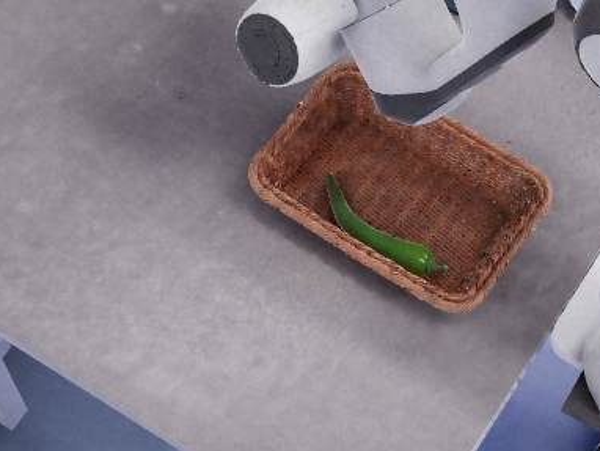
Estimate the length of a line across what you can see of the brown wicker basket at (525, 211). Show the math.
Real size ~ 29.1 cm
Edges: (287, 117), (515, 255)
Size in pixels = sqrt((515 - 287)**2 + (255 - 117)**2) = 267 px
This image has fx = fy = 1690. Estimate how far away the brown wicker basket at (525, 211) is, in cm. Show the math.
Distance = focal length * real size / size in pixels = 1690 * 29.1 / 267 = 184.2 cm
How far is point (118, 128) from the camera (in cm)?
190.0
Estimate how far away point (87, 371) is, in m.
1.77
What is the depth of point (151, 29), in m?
1.96
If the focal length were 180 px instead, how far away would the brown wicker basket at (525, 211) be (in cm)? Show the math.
Distance = focal length * real size / size in pixels = 180 * 29.1 / 267 = 19.6 cm
